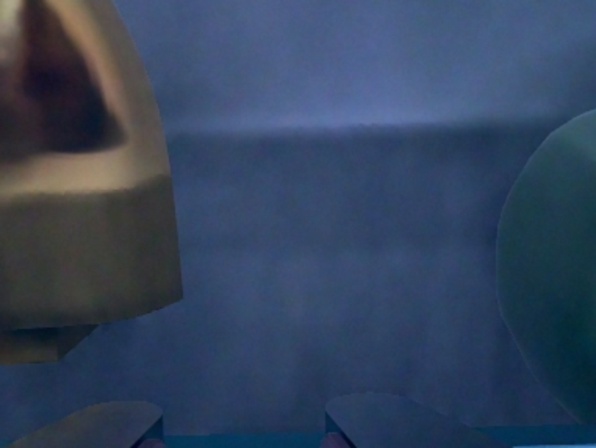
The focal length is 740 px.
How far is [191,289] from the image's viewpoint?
0.960 meters

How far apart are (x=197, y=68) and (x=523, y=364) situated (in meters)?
0.567

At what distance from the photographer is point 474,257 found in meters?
0.966

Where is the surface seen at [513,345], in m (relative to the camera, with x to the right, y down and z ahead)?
(0.278, 0.156, 0.977)

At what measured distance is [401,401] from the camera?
16.9cm

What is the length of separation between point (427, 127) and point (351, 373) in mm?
332

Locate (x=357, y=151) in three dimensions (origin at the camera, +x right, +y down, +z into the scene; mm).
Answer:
(76, -94, 951)

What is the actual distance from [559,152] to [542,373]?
0.742 ft

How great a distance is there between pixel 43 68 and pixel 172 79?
351 mm

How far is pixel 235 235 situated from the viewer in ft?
3.137

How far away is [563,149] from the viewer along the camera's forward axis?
2.498 feet

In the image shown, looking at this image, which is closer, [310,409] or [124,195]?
[124,195]

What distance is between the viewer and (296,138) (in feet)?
3.110

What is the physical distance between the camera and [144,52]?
0.934 metres

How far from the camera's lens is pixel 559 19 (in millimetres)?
944

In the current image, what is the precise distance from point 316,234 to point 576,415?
1.245 ft

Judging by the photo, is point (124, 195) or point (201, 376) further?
point (201, 376)

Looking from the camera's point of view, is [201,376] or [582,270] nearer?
[582,270]

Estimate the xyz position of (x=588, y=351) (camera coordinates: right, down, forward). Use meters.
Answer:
(0.231, 0.101, 0.605)

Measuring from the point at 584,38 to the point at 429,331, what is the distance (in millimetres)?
421

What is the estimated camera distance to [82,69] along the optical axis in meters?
0.598
